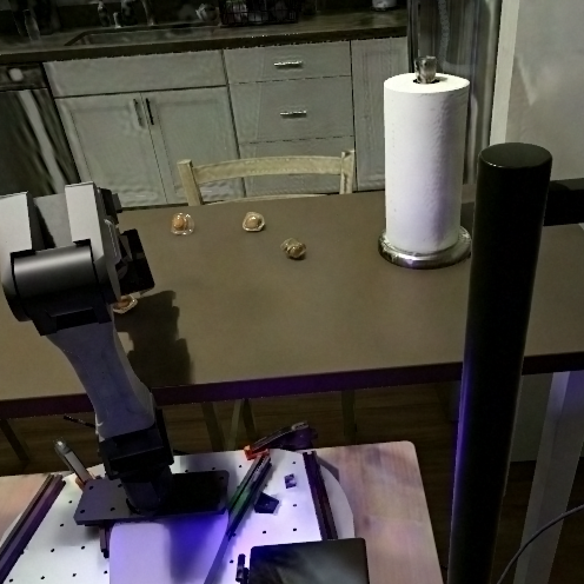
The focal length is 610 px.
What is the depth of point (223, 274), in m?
1.150
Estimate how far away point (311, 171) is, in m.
1.577
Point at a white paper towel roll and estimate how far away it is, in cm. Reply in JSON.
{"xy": [433, 171], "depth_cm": 103.3}
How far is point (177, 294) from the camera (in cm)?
110.2
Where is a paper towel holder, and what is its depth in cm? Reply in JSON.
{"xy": [405, 258], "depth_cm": 112.3}
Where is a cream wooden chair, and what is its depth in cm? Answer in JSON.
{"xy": [318, 161], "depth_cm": 156.0}
